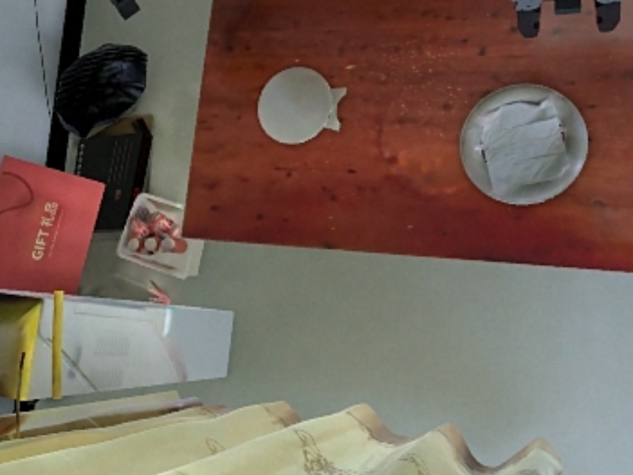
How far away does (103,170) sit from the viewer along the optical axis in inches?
100.10

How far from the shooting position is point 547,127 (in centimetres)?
141.1

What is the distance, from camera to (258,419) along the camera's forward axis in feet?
6.471

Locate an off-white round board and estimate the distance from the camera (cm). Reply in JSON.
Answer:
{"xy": [284, 100], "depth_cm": 160.6}

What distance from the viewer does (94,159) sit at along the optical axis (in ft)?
8.401

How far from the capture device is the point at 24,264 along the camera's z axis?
2.262 metres

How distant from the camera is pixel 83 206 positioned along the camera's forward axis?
2349 millimetres

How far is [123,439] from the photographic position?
1416 millimetres

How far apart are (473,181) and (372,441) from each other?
2.638ft

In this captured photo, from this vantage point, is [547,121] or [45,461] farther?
[547,121]

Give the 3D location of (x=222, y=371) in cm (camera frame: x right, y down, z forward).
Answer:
(-29.7, 42.0, 234.1)

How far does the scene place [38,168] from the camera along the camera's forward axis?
229.4 centimetres

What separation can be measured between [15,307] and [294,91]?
75.1 cm

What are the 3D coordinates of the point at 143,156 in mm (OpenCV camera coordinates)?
(-604, -284, 2532)

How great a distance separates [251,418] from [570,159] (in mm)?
1055

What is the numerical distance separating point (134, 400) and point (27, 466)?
0.964m

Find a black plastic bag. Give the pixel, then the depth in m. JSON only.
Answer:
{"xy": [92, 96], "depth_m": 2.492}
